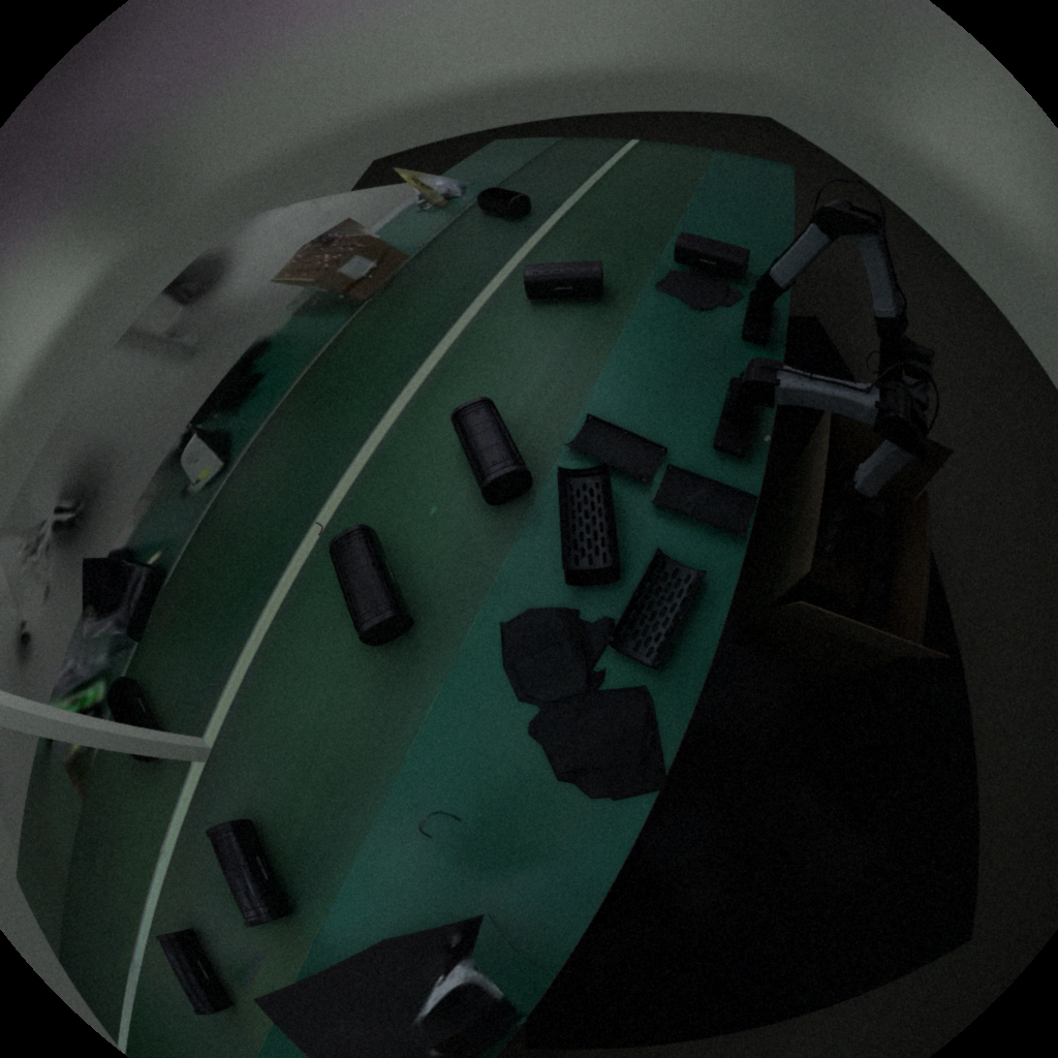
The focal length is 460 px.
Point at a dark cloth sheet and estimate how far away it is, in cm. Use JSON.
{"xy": [561, 643], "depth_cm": 72.6}
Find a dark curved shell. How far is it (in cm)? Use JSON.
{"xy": [626, 650], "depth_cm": 69.7}
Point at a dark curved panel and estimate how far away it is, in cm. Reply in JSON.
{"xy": [620, 457], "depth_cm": 86.6}
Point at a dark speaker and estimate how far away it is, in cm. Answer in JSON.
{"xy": [559, 284], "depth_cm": 106.5}
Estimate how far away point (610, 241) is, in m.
1.239
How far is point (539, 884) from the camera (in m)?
0.561
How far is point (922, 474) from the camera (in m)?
0.945
